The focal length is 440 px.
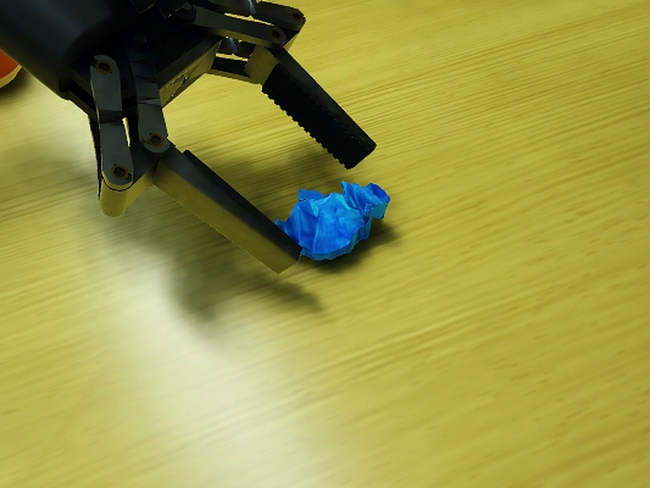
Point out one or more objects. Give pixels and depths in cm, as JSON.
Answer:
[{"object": "blue crumpled paper", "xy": [312, 221], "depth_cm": 21.1}]

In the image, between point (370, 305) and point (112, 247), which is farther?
point (112, 247)

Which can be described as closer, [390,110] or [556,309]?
[556,309]

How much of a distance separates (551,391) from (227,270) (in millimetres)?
149

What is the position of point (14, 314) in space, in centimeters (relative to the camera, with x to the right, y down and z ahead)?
(-15.4, 3.5, 20.7)

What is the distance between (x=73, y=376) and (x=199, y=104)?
206 millimetres

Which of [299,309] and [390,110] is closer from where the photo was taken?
[299,309]

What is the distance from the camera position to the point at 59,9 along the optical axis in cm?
15.4

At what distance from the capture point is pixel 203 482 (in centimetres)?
15.7

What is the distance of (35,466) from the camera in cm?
16.2

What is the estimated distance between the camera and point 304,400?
17.4 cm

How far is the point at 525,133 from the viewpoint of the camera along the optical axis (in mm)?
269

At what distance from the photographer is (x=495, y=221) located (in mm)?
227

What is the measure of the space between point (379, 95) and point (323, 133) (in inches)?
3.87

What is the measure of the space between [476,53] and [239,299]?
0.260 m

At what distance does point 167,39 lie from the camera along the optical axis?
0.183m

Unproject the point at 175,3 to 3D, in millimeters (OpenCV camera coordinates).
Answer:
(-55, -88, 157)

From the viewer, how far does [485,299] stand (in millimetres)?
199
